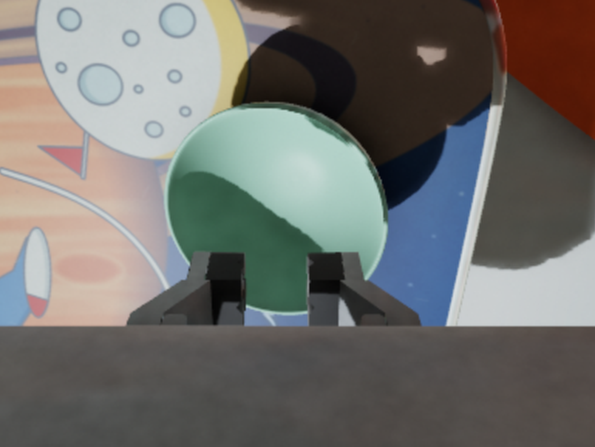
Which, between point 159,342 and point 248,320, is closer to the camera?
point 159,342

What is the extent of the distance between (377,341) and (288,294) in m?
0.103

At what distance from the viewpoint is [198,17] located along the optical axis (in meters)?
0.228

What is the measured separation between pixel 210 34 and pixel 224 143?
0.123ft

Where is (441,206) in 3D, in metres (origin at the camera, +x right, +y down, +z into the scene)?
(0.052, -0.006, 0.242)

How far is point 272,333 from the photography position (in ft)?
0.461

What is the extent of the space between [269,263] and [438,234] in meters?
0.063

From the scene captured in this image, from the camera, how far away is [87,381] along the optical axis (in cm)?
12.7

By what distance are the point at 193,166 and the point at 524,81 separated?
28.2 centimetres

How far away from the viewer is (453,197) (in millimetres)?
239

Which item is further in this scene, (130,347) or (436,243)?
(436,243)

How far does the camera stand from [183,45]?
0.234m

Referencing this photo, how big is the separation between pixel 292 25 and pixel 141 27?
5.5 cm

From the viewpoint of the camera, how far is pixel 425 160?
0.770 ft

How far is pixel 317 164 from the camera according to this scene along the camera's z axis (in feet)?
0.783

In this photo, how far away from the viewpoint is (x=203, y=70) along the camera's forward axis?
23.6 cm

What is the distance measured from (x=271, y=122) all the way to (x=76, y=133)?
84 millimetres

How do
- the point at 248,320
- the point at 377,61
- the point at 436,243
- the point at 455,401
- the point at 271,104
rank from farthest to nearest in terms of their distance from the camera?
the point at 248,320 > the point at 436,243 > the point at 377,61 > the point at 271,104 > the point at 455,401

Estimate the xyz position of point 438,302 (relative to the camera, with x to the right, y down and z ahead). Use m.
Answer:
(0.054, 0.030, 0.261)

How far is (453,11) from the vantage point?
8.24 inches

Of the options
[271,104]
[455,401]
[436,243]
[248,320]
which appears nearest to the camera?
[455,401]

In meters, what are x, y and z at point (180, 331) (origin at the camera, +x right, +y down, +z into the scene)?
(-0.025, 0.023, 0.141)

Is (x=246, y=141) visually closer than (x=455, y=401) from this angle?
No
